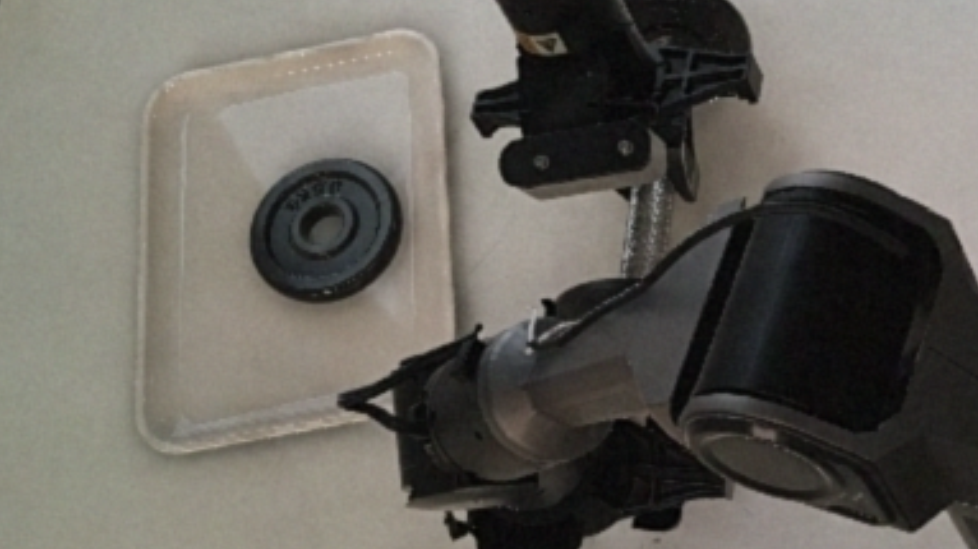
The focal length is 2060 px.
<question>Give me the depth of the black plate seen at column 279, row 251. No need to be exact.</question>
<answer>1.2 metres.</answer>
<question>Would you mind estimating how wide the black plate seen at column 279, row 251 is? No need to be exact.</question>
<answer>0.1 metres.</answer>
